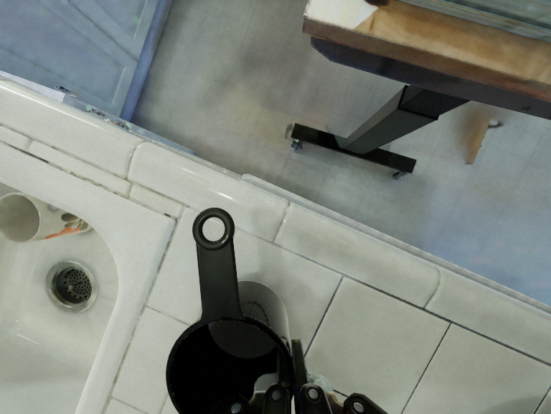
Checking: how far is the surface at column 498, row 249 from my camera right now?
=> 1.070 m
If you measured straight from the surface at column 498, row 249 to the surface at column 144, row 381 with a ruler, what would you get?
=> 1.560 m
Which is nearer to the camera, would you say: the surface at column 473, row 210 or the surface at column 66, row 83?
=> the surface at column 66, row 83
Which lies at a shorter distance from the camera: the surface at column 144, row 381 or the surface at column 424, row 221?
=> the surface at column 144, row 381
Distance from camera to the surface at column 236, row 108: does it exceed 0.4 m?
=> yes
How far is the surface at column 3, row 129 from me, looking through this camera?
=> 0.202 m
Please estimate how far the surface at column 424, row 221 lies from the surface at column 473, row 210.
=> 0.252 m
